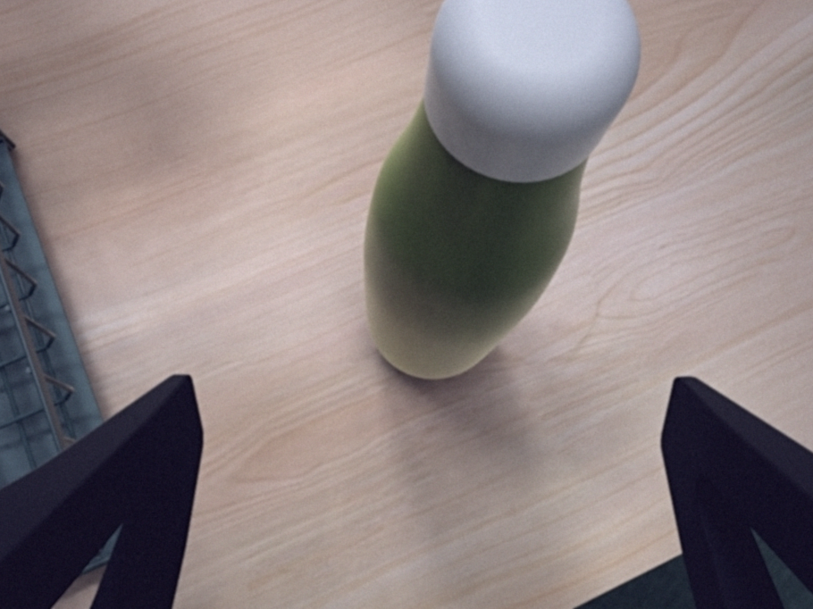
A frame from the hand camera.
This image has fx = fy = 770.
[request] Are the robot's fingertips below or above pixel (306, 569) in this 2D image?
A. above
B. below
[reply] A. above
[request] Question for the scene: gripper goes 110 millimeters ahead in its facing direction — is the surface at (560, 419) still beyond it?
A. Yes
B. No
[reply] A. Yes
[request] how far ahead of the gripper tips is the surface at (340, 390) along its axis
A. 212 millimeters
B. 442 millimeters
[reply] A. 212 millimeters
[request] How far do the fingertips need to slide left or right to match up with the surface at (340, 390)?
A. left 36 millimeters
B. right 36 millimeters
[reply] A. left 36 millimeters
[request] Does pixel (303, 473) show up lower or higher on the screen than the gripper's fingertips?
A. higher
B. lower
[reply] B. lower
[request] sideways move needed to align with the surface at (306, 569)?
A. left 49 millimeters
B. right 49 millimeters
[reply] A. left 49 millimeters
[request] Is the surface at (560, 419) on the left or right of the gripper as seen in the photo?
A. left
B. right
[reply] B. right
